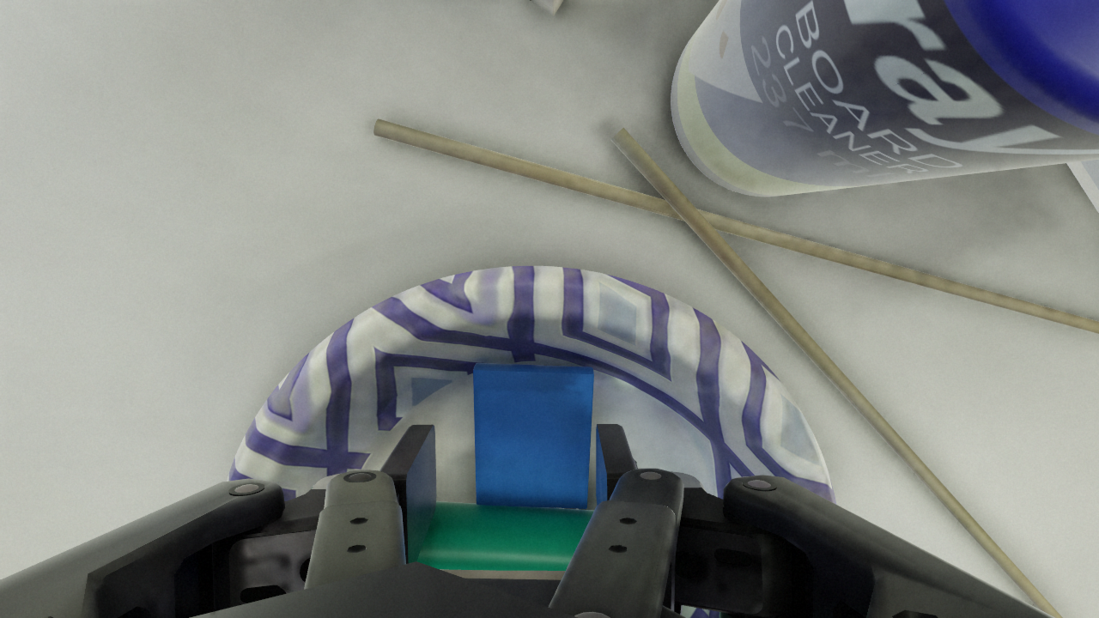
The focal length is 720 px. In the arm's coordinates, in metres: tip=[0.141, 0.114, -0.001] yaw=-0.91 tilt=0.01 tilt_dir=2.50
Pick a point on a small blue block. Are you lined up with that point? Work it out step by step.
Small blue block: at (510, 460)
Where the gripper would land: (517, 457)
Offset right in the picture ≈ -0.002 m
Offset up in the picture ≈ -0.001 m
Picture right, in the arm's axes = (cos(yaw), sin(yaw)) = (cos(-0.91), sin(-0.91)) = (0.614, -0.790)
Picture up, in the arm's axes = (-sin(yaw), cos(yaw)) = (0.790, 0.614)
Move = offset right · picture right + offset up · picture up = -0.002 · (0.614, -0.790) + (-0.001) · (0.790, 0.614) = (-0.002, 0.001) m
New position = tip + move = (0.141, 0.114) + (-0.002, 0.001) = (0.139, 0.115) m
Distance to move = √((-0.002)² + 0.001²) = 0.002 m
Lined up (within 0.02 m)? 0.002 < 0.02, so yes
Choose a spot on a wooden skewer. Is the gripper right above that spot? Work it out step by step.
Wooden skewer: at (799, 334)
Where the gripper would land: (517, 457)
Offset right in the picture ≈ 0.075 m
Offset up in the picture ≈ 0.031 m
Picture right, in the arm's axes = (cos(yaw), sin(yaw)) = (cos(-0.91), sin(-0.91)) = (0.614, -0.790)
Picture up, in the arm's axes = (-sin(yaw), cos(yaw)) = (0.790, 0.614)
Move = offset right · picture right + offset up · picture up = 0.075 · (0.614, -0.790) + 0.031 · (0.790, 0.614) = (0.071, -0.040) m
New position = tip + move = (0.141, 0.114) + (0.071, -0.040) = (0.212, 0.074) m
Distance to move = √(0.071² + (-0.040)²) = 0.081 m
Lined up (within 0.02 m)? 0.081 ≥ 0.02, so no
